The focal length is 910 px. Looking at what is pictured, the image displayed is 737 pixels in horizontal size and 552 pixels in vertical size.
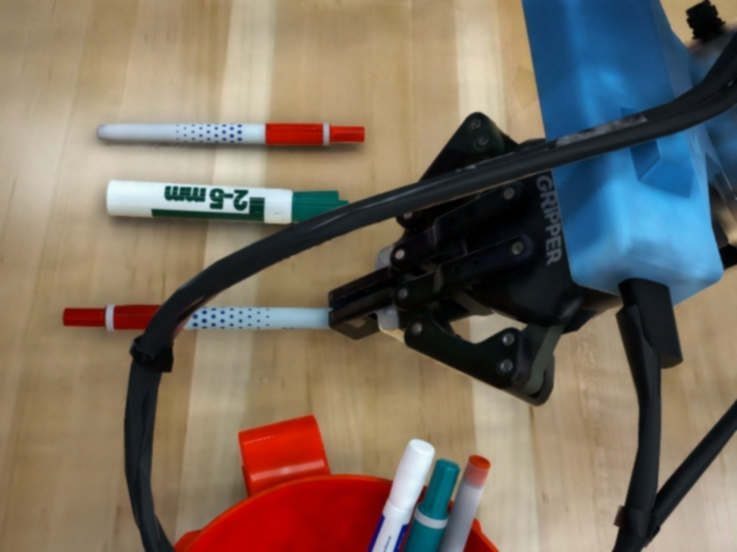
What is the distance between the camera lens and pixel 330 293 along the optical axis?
1.346 ft

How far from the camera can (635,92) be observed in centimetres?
25.1

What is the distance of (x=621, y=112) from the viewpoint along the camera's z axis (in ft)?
0.796

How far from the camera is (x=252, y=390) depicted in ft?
1.378

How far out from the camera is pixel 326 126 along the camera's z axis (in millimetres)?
477

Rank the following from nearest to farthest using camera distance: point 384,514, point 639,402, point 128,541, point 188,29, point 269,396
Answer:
1. point 639,402
2. point 384,514
3. point 128,541
4. point 269,396
5. point 188,29

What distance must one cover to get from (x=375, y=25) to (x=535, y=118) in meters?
0.109

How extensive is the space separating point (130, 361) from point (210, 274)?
0.210 m

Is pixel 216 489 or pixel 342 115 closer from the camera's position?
pixel 216 489

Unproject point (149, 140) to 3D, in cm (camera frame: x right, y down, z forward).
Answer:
(-11.4, -7.1, 47.3)

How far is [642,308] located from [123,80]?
0.356m

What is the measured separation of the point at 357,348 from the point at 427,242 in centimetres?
7.9

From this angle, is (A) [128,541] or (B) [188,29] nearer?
(A) [128,541]

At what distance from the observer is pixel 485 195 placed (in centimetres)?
36.4

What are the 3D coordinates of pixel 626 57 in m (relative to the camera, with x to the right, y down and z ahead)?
(0.073, -0.062, 0.257)

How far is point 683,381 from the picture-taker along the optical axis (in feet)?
1.452

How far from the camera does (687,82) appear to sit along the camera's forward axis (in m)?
0.286
